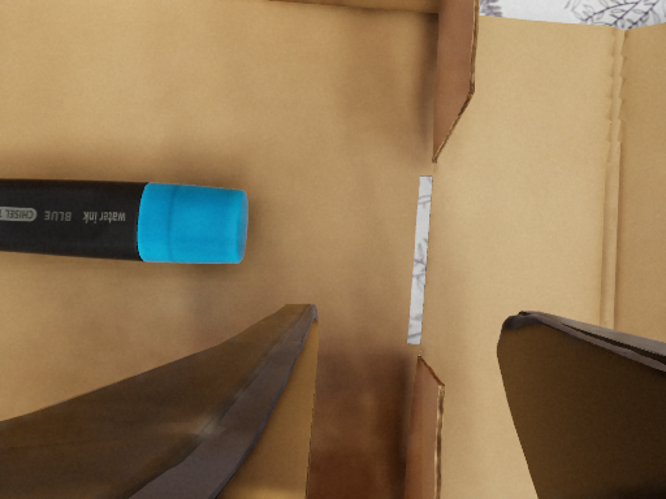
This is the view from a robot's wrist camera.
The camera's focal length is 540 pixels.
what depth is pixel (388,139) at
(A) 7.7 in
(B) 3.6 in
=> A
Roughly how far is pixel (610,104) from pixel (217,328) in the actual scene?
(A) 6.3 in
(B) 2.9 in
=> A
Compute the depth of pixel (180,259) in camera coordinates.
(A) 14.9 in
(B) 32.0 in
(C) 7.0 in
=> C
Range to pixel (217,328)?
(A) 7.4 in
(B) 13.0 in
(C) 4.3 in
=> A
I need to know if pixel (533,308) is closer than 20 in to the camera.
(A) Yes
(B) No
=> A
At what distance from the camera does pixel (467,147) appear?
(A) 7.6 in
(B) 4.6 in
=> A
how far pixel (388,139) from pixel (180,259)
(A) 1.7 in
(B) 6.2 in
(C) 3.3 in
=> C
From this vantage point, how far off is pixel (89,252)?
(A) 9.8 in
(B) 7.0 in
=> B
